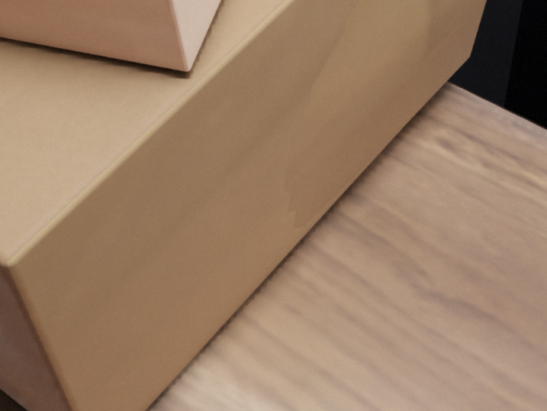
Pixel x=1, y=56 and pixel x=304, y=355: distance? Measure in cm. Answer: around 10.5 centimeters
What is the range offset of pixel x=519, y=26 behind pixel x=30, y=406? Measure in cm. Answer: around 64.4 centimeters
Range to pixel x=210, y=179? Measure in cm. Answer: around 23.1 centimeters
